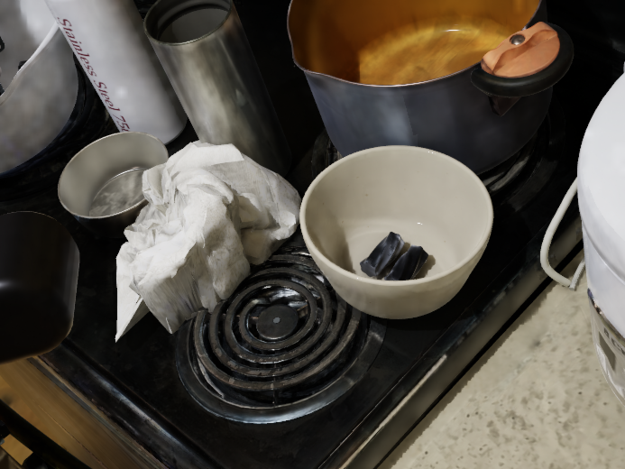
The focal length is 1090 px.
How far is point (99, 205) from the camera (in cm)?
107.0
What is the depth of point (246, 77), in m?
0.942
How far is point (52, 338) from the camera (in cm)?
29.7
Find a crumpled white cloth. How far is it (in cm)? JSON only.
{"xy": [209, 224], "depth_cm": 88.9}
